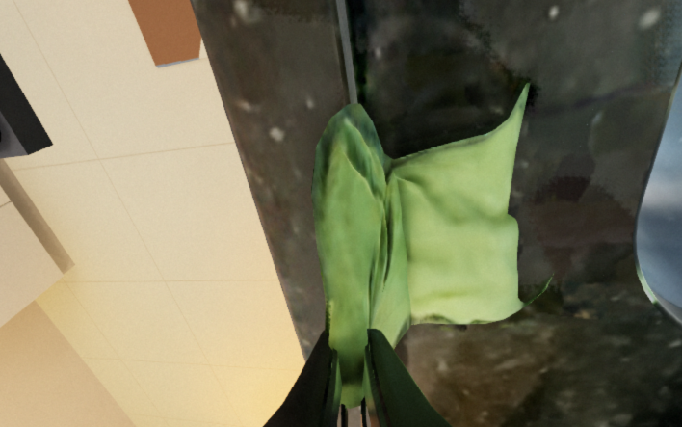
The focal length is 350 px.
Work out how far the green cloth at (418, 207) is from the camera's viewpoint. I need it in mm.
143
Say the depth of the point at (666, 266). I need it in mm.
217
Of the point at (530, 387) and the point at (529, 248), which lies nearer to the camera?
point at (529, 248)
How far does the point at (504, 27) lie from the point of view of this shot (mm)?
113
